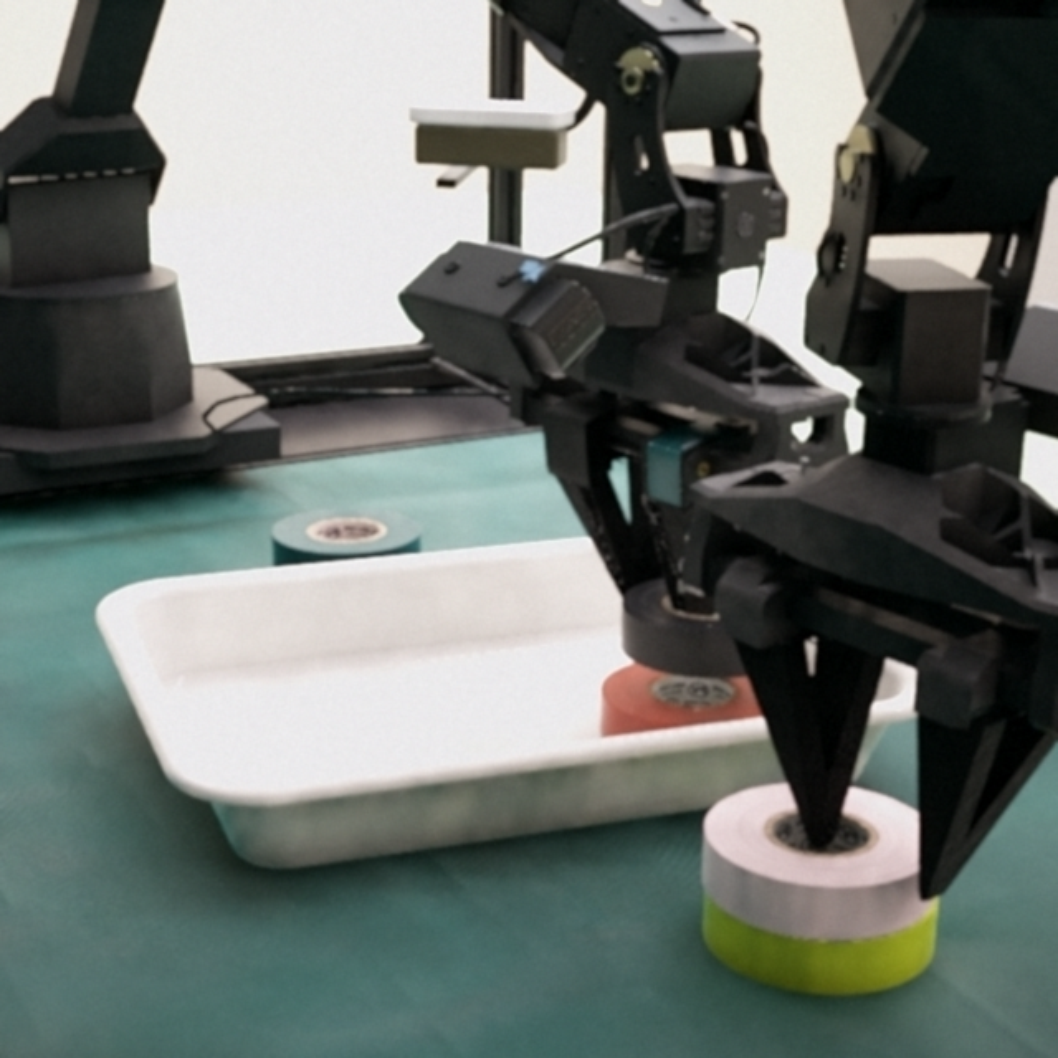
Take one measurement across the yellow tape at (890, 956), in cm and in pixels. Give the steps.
Actual size ≈ 7.4 cm
Edge pixels: (704, 940), (933, 948)
Apparent size = √((933 − 704)² + (948 − 940)²) = 229 px
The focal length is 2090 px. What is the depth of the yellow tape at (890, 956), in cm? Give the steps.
Depth = focal length × actual size / apparent size = 2090 × 7.4 / 229 = 67.5 cm
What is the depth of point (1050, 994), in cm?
66.2
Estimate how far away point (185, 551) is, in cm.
107.3
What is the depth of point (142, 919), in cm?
69.9
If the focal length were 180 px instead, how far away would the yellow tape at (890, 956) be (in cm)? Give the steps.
Depth = focal length × actual size / apparent size = 180 × 7.4 / 229 = 5.8 cm
